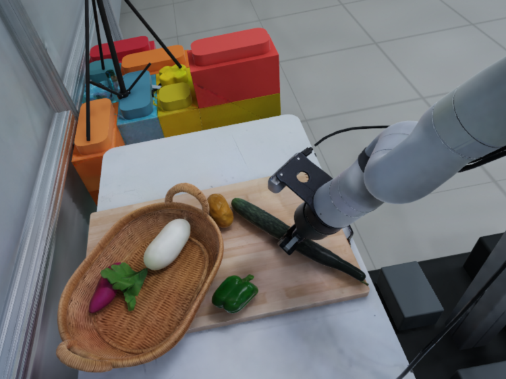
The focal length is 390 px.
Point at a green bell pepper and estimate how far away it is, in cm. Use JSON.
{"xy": [236, 292], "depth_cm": 72.3}
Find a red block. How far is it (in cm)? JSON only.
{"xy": [246, 75], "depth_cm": 136.6}
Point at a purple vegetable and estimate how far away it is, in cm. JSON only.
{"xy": [103, 287], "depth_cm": 79.0}
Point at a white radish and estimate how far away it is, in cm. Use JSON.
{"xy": [132, 284], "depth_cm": 80.3}
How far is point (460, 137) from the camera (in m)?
0.366
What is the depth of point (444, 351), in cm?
106.8
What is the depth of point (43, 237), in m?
1.066
